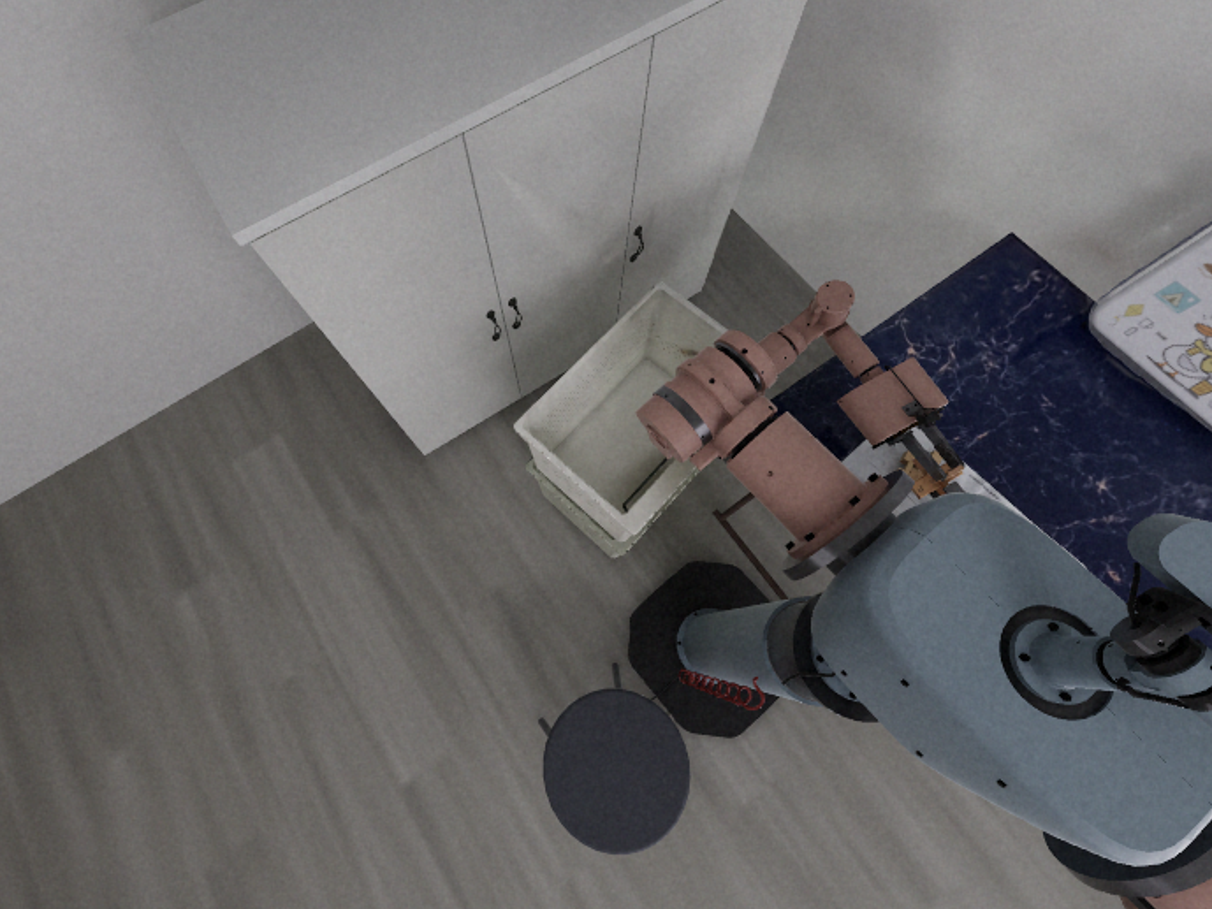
the stool at pixel x=642, y=760 - width ... 0.3m
